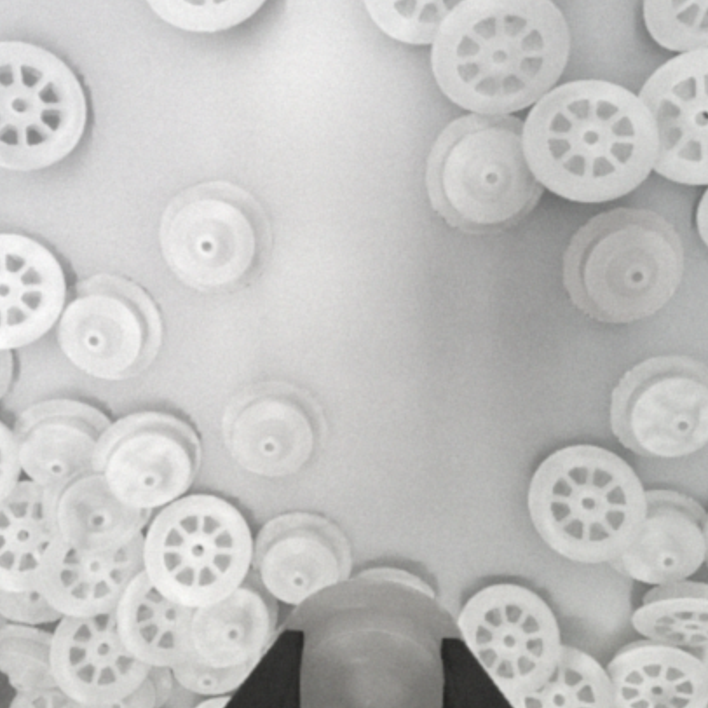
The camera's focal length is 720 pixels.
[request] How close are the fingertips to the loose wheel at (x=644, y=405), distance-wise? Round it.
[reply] Approximately 10 cm.
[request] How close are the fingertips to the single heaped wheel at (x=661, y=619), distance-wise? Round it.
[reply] Approximately 12 cm.
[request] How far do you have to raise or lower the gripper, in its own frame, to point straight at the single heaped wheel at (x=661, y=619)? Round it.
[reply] Down by 5 cm.
